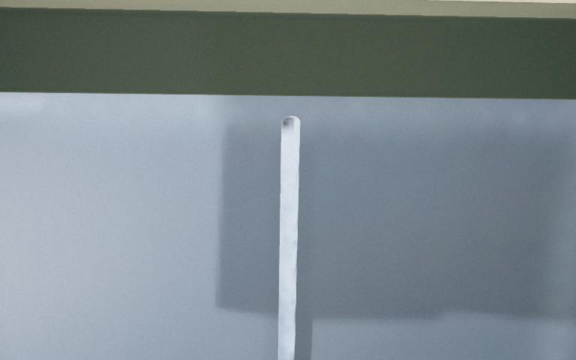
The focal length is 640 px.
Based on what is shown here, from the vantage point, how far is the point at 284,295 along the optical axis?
111 mm

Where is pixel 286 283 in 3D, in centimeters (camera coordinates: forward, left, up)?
(11.0, 0.0, -1.8)

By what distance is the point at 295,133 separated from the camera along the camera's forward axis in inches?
4.02

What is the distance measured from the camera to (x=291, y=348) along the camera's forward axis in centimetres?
11.4

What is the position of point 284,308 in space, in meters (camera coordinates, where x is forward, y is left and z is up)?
(0.112, 0.001, -0.022)

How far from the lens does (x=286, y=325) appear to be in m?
0.11

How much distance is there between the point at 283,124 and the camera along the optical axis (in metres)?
0.10

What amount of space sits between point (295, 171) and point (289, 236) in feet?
0.04

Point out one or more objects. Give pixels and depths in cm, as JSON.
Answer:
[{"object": "thin silver rod", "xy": [286, 165], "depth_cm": 10.3}]

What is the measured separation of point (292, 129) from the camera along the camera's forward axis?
101 mm

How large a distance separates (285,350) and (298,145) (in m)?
0.04

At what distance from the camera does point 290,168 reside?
4.08 inches

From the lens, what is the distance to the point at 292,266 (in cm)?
10.9

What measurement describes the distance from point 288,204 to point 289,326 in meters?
0.02
